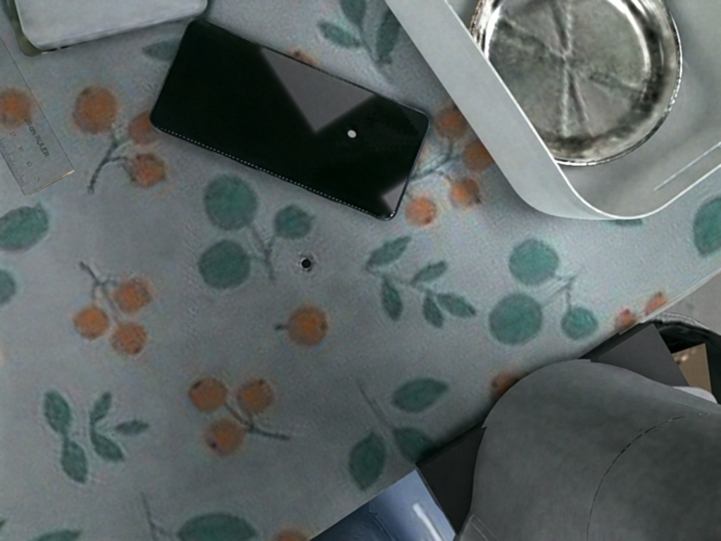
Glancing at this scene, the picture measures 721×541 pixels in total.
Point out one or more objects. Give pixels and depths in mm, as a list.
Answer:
- black smartphone [325,139]: 480 mm

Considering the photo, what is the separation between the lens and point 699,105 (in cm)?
50.7

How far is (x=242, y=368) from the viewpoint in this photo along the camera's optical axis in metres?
0.47

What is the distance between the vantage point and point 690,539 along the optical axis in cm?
26.5

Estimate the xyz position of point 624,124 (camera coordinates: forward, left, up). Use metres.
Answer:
(0.503, -0.169, 0.093)

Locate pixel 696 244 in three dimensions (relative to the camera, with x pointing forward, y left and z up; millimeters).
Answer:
(508, -218, 17)

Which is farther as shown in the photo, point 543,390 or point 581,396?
point 543,390

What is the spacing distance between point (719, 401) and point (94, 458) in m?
0.84

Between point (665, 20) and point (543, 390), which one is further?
point (665, 20)

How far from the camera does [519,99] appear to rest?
49.8cm

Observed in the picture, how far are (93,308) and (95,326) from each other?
1.1 centimetres

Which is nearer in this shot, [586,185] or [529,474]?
[529,474]

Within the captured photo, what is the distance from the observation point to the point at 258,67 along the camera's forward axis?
47.9 centimetres

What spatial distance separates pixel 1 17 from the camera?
47.2 cm

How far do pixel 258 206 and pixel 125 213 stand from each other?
3.12 inches

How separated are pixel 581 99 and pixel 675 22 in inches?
3.08

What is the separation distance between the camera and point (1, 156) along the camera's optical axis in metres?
0.47

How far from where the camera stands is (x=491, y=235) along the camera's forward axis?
1.624ft
